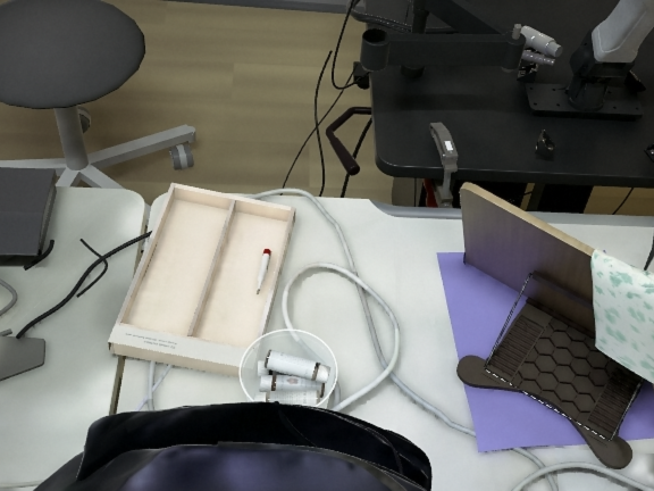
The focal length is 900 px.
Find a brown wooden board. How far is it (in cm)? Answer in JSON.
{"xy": [547, 341], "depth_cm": 124.0}
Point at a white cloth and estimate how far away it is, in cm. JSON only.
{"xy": [650, 305], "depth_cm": 100.3}
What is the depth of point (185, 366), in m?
1.140
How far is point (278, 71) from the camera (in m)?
2.663
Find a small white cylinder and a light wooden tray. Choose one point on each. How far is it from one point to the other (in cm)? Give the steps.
Small white cylinder: pixel (279, 385), depth ~ 109.4 cm
Light wooden tray: pixel (220, 304), depth ~ 121.3 cm
Offset across the image ~ 13.3 cm
Depth offset = 121.3 - 109.4 = 11.9 cm
Distance = sqrt(offset across the image**2 + depth offset**2) = sqrt(13.3**2 + 11.9**2) = 17.8 cm
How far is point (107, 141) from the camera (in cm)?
238.9
